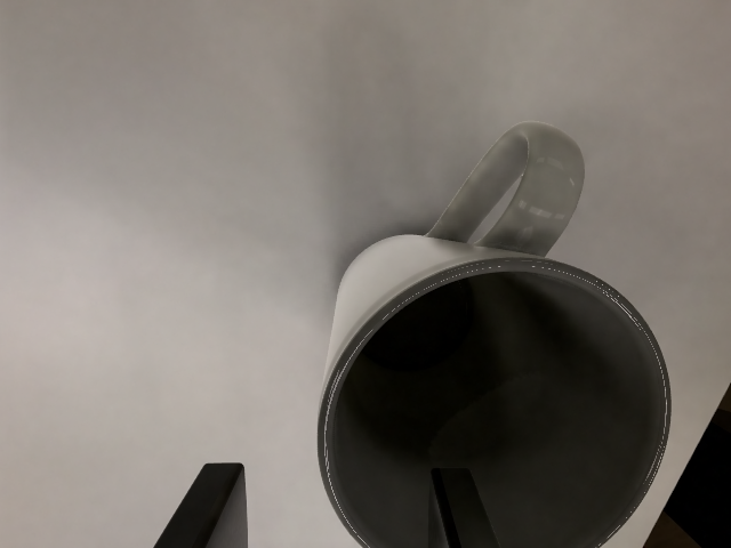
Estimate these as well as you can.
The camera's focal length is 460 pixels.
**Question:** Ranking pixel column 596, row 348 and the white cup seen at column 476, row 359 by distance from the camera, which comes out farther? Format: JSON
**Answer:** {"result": "white cup seen at column 476, row 359"}

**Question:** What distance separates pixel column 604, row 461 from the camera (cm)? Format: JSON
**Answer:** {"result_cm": 12.4}

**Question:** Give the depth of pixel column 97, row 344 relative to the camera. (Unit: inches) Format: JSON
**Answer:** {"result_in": 8.8}

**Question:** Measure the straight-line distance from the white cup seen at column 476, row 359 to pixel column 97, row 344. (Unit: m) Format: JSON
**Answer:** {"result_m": 0.181}

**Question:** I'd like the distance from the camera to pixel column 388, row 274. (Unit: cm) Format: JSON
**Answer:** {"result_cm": 12.4}

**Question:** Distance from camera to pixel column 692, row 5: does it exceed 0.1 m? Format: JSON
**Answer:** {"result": true}

